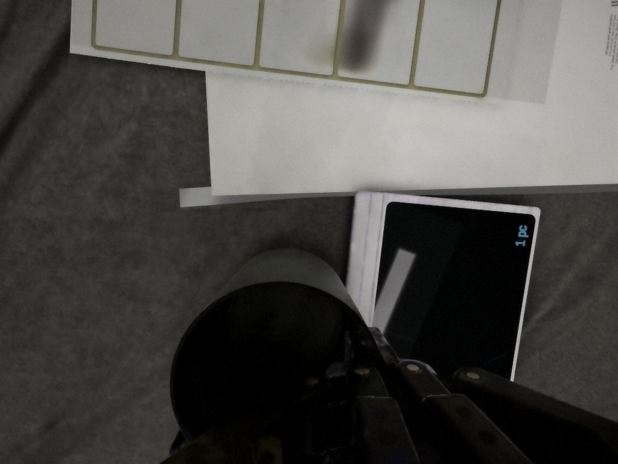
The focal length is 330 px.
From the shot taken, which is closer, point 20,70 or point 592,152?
point 20,70

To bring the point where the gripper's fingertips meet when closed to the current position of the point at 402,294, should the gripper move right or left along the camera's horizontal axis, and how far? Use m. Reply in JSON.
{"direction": "right", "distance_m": 0.036}

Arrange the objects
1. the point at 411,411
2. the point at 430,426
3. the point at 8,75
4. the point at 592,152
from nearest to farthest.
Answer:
the point at 430,426, the point at 411,411, the point at 8,75, the point at 592,152

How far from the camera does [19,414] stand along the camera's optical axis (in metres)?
0.233

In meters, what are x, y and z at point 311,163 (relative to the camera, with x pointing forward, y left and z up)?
(0.222, -0.002, 0.046)

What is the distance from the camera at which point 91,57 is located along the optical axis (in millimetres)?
211

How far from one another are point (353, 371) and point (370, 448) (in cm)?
4.1

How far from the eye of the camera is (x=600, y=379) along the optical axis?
250 mm

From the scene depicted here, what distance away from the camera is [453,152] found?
22.6 centimetres

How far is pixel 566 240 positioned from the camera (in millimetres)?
240

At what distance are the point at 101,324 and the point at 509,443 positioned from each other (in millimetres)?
243

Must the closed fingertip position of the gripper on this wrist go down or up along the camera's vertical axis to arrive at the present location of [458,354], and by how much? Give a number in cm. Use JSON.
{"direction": "down", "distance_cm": 2.5}

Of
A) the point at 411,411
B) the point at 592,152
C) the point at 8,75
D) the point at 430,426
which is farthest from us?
the point at 592,152

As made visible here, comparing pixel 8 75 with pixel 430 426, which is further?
pixel 8 75

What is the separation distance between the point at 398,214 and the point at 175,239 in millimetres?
149

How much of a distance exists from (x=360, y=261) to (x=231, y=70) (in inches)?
5.80

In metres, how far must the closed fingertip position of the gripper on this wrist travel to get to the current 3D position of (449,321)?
0.092

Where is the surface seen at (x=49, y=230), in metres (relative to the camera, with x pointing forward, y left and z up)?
(0.220, 0.171, 0.001)

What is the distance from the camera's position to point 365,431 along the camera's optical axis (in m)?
0.079

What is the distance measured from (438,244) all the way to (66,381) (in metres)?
0.271

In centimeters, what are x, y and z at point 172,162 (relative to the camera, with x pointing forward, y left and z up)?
(22.0, 9.0, 4.6)

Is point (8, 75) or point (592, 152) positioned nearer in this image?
point (8, 75)

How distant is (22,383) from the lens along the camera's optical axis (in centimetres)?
23.0

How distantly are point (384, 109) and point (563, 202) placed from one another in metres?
0.144

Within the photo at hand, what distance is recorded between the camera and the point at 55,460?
0.236 meters

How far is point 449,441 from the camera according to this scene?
0.266 ft

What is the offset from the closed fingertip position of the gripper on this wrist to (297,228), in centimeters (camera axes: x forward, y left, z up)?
(6.7, 3.3, 6.0)
